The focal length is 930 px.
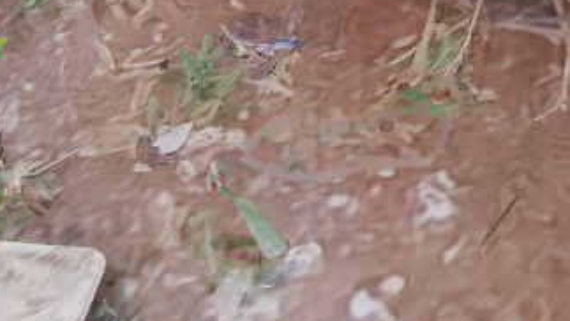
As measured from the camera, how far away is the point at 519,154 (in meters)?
0.486

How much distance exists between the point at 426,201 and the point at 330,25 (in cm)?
16.2

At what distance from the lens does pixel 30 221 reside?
55.7cm

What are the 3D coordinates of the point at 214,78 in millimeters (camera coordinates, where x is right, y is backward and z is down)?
(-43, -567, -50)

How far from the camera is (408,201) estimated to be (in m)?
0.483

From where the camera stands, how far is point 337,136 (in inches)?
20.95

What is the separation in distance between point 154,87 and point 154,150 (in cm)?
7.2

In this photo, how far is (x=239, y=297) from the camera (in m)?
0.475

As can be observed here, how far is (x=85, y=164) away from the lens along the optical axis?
57.5cm

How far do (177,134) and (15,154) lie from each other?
4.93 inches

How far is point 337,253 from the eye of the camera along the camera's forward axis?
474 mm

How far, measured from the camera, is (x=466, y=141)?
50.2 cm

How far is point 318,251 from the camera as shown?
1.561 feet

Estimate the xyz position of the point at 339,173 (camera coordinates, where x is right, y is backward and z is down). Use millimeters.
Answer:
(31, -515, 7)

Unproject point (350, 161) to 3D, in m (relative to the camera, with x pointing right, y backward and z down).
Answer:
(0.037, -0.517, 0.000)

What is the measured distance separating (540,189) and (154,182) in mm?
217
